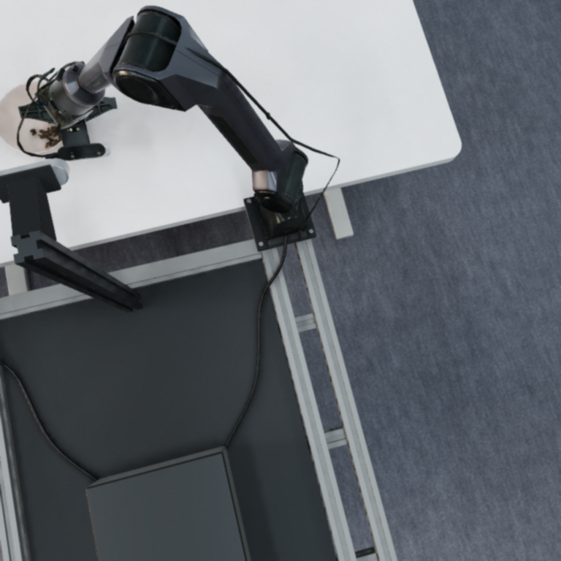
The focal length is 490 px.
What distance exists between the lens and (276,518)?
865mm

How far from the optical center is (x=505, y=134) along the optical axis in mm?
1876

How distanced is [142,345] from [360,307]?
98.4cm

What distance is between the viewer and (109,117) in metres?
1.024

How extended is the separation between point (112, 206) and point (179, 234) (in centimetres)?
76.5

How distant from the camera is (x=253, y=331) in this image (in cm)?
92.3

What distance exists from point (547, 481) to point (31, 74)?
191.1cm

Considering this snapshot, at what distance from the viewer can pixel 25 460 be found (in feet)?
2.843

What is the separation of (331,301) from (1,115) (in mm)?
1136

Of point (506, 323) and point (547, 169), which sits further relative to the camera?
point (547, 169)

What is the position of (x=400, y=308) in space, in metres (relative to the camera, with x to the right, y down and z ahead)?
(0.427, 0.100, 1.737)

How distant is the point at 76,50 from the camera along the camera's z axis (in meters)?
1.048

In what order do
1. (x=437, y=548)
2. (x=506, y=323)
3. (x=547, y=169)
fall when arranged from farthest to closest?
(x=547, y=169) → (x=506, y=323) → (x=437, y=548)

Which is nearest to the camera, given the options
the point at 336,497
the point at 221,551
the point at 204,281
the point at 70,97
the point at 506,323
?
the point at 70,97

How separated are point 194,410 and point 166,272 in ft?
0.852

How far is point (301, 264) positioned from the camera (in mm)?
933

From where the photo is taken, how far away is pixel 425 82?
42.00 inches

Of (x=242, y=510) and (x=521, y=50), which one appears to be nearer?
(x=242, y=510)

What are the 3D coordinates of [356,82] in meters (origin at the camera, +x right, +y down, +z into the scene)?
(0.164, -0.430, 1.061)

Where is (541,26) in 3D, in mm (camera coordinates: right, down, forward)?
(1051, -1021, 1967)

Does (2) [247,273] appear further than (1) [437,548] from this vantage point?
No

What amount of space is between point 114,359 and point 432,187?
136.3cm

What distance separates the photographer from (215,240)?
5.759ft
